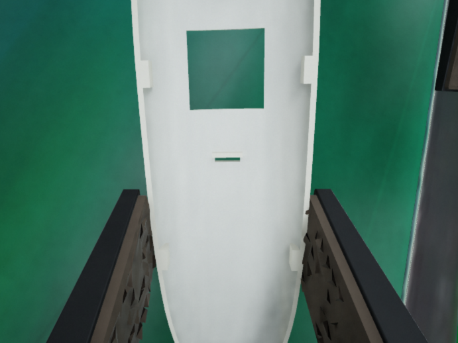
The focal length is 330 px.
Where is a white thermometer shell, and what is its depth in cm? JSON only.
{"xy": [258, 204], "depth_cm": 8.9}
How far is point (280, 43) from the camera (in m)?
0.078
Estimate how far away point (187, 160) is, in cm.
8.7
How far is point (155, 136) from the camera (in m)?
0.081
